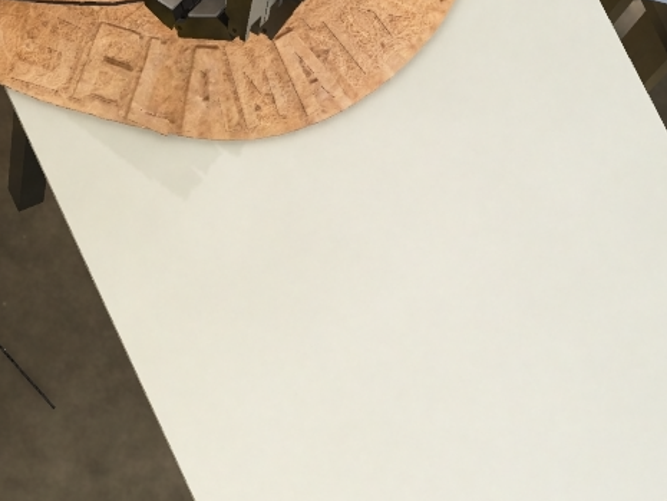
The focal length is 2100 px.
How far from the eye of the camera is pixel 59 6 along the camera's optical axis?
82.45 inches

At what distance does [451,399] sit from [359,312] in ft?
0.409

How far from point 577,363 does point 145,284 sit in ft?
1.432

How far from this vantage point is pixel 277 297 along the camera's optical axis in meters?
2.063

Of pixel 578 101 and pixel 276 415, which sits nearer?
pixel 276 415

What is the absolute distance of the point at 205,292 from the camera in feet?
6.733

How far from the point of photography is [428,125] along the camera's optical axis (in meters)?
2.136

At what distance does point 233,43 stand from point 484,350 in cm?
39.8

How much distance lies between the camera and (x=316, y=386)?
204.7cm

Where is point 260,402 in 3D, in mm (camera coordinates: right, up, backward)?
(-70, -147, -2033)

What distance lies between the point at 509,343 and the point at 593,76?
30.4cm

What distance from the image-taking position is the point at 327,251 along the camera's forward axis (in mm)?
2084

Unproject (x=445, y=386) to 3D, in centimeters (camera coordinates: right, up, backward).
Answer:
(11.0, -13.4, -206.8)

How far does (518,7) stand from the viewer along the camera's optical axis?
2.187m

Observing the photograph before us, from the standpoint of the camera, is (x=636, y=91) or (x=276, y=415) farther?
(x=636, y=91)

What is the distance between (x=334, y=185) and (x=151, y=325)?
0.766ft

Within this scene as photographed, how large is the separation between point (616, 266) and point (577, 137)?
0.141 meters

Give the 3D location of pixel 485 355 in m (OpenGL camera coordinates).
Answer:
(0.151, -0.104, -2.084)

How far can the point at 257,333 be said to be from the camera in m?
2.050

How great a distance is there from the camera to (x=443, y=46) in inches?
85.08

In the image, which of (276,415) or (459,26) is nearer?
(276,415)
